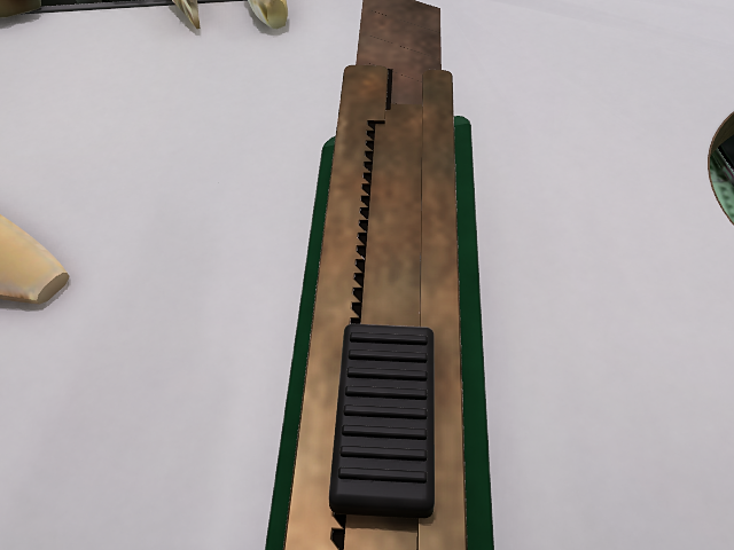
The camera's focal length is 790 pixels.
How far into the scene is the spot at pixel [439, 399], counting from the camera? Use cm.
10.9 cm or so.
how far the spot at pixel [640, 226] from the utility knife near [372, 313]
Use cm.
About 10.1 cm, straight-line.
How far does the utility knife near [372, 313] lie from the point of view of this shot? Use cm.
Around 12.0 cm.
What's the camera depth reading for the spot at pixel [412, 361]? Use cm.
10.9 cm from the camera.
